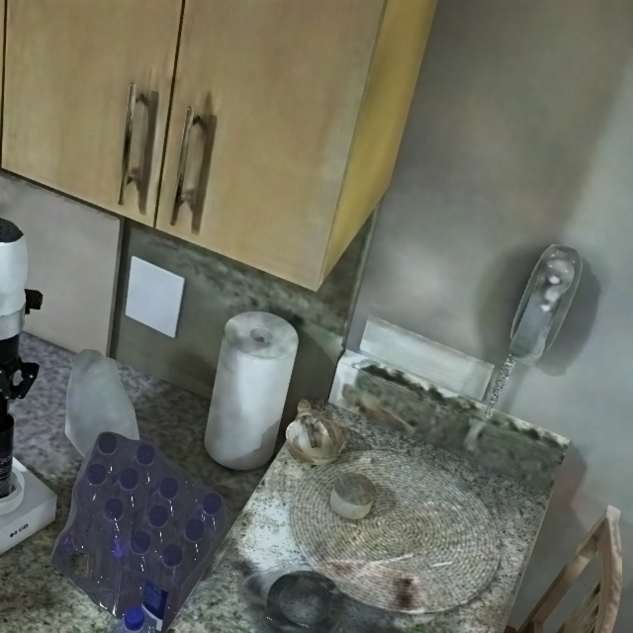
Distance, the wooden chair @ (608, 541) to the round placemat @ (434, 547)? (Unit: m)
=> 0.30
please estimate depth for the wall cupboard door @ (252, 62)
(Unit: m)
=> 1.77
Using depth, how far is the point at (583, 320) from the wall cupboard door @ (252, 62)? (Unit: m)
=> 0.78
Depth estimate for the wooden chair @ (608, 541), please. (Unit: m)
=> 2.19
how far is the paper towel roll @ (239, 375) from the point at (147, 106) in real life
(Unit: m)
=> 0.60
Where along the depth axis is the point at (147, 106), counting from the camera? (Unit: m)
=> 1.88
What distance separates the paper towel roll @ (239, 375) from the camera? (Unit: m)
=> 2.30
